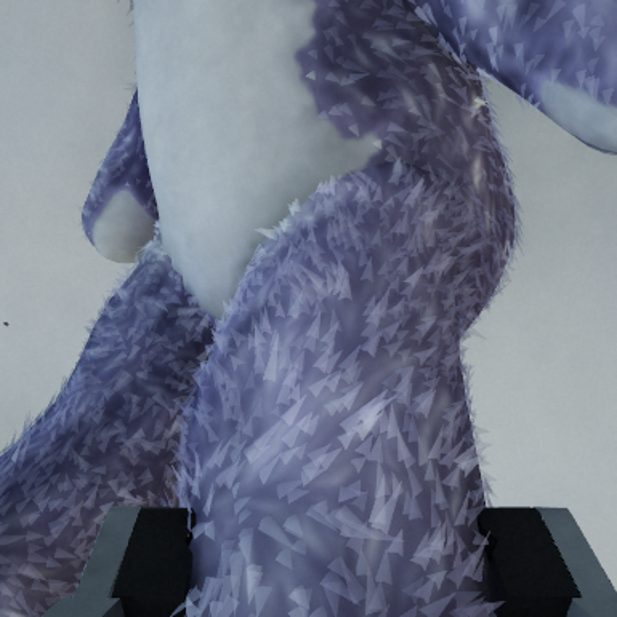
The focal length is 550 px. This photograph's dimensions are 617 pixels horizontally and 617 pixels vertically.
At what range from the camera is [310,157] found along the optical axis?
12.2 cm

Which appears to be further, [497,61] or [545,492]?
[545,492]

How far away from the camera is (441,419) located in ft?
0.285

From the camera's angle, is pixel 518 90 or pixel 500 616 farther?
pixel 518 90

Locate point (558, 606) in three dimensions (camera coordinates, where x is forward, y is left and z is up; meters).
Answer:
(0.071, -0.033, -0.039)

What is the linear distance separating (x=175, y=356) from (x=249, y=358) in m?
0.055

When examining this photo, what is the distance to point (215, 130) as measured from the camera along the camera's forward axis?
0.414 feet

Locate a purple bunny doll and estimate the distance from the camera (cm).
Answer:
(300, 327), 9.2 cm

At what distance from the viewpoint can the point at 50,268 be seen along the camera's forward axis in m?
0.315

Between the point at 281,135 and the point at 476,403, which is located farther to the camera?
the point at 476,403

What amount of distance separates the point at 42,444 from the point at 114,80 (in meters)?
0.209

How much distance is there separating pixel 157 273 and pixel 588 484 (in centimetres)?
36.5

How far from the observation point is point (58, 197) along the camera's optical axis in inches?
11.77

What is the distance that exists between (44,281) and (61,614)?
286mm

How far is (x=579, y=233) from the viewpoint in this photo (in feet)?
1.028

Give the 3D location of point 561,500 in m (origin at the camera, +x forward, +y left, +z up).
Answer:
(0.395, -0.183, -0.139)

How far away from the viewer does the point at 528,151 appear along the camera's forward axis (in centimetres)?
29.4

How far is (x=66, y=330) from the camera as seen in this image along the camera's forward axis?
0.332 m
